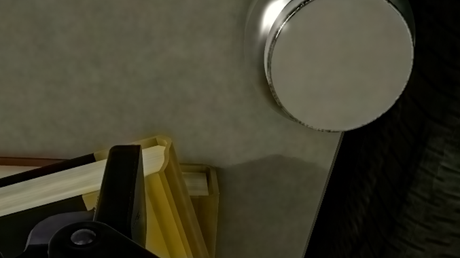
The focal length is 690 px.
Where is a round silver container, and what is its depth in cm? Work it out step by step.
Location: (346, 34)
Endpoints: (284, 111), (392, 2)
Apparent size = √((392 − 284)² + (111 − 2)²) = 153 px
Actual size ≈ 6.3 cm
Distance = focal length × actual size ÷ apparent size = 690 × 6.3 ÷ 153 = 28.4 cm
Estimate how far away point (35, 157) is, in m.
0.383
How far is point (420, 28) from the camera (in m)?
0.487
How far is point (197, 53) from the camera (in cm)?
35.6
